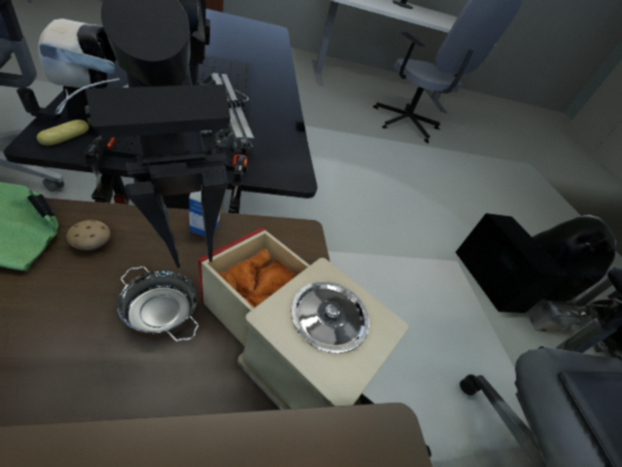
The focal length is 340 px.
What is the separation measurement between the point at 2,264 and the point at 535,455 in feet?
4.66

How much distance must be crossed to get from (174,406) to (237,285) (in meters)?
0.16

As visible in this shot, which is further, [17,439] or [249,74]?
[249,74]

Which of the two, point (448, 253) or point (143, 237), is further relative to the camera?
point (448, 253)

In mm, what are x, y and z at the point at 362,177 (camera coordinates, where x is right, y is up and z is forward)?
(331, 362, 2215)

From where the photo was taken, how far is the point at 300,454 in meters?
0.29

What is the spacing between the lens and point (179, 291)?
51.5 cm

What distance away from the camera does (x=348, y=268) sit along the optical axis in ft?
5.31

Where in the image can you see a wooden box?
[268, 344]

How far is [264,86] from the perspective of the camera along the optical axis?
1.09 meters

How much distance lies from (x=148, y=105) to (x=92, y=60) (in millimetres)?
562

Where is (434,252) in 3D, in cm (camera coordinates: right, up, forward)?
(67.1, -10.3, 185.1)

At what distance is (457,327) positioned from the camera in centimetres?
151.9

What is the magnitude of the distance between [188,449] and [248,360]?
0.576ft

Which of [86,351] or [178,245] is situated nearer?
[86,351]

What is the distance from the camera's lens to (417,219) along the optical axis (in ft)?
6.66

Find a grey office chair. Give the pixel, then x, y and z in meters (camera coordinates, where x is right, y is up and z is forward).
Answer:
(550,428), at (0.556, -0.452, 0.793)

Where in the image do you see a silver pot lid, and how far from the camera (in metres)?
(327, 313), 0.404 metres

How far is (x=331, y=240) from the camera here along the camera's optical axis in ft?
5.65

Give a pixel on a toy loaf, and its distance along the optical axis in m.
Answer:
(53, 137), 0.662 m

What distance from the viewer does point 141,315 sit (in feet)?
1.56

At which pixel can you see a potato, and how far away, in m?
[90, 230], 0.522 m

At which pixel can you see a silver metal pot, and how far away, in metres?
(172, 305), 0.495 metres
